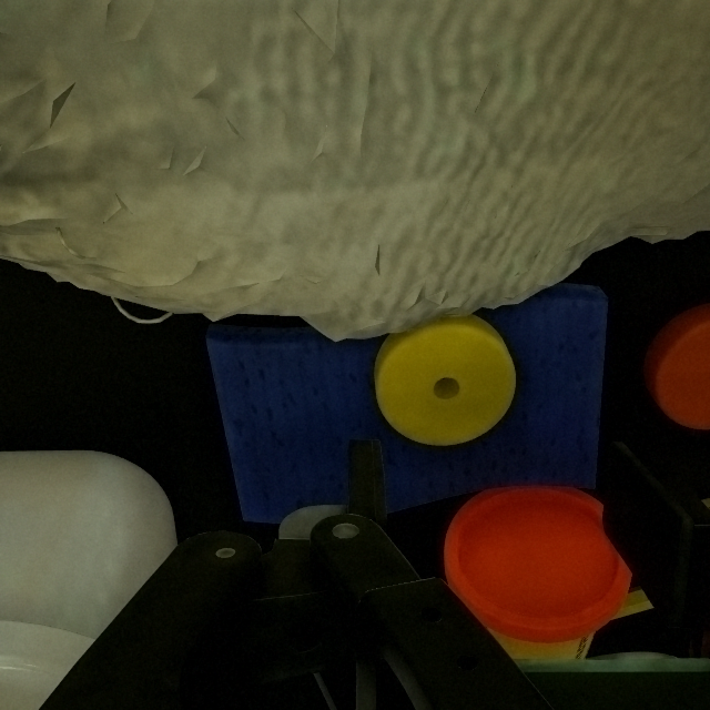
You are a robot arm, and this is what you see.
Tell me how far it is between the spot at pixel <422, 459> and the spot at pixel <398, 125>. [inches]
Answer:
roughly 3.9 in
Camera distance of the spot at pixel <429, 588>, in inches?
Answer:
Maybe 3.9 in.
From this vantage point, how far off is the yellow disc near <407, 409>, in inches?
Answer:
That's 7.7 in.
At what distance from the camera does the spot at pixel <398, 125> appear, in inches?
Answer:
Maybe 6.1 in.
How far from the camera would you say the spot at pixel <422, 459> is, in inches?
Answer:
Approximately 8.6 in.
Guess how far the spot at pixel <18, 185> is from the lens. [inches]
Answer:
Approximately 6.0 in.
